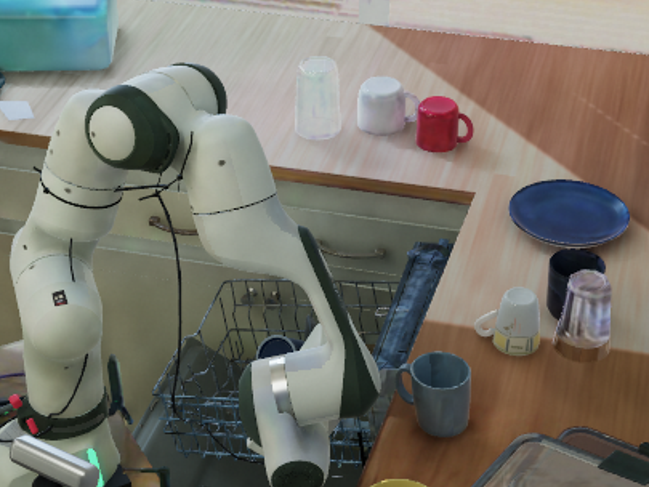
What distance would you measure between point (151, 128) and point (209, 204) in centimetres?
11.7

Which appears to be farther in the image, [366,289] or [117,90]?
[366,289]

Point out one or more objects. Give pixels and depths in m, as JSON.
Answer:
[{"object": "blue plate", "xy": [545, 218], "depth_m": 2.494}]

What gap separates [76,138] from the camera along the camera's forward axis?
1.828 meters

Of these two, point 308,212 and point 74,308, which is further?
point 308,212

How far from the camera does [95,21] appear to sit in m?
2.888

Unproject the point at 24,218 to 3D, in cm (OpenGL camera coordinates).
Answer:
(-60.9, 5.1, -289.3)

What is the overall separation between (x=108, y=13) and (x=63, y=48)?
4.62 inches

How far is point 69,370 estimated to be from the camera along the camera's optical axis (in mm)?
1994

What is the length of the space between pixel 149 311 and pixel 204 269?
178mm

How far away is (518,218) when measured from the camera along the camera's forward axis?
8.149 ft

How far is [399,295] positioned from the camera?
2439 mm

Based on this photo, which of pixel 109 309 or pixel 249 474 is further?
pixel 109 309

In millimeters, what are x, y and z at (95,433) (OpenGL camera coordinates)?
(-337, -279, -2092)

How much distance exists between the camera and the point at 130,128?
1.717 meters

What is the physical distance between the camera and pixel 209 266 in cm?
284.9

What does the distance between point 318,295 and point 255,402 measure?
16.0 cm

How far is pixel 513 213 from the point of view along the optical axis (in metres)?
2.482
